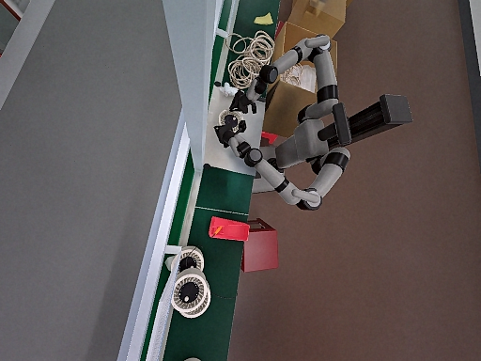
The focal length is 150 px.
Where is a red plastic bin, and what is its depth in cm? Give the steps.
Pixel: (235, 228)
Edges: (227, 238), (231, 220)
Span in pixels = √((231 − 227)² + (238 − 220)²) = 18 px
True span ≈ 10.0 cm
Depth = focal length × true span ÷ span in pixels = 150 × 10.0 ÷ 18 = 83.3 cm
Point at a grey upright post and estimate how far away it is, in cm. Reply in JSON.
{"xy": [189, 17], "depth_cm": 12.7}
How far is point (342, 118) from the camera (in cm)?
62.0
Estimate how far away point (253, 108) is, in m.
0.800
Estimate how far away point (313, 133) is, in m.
0.744
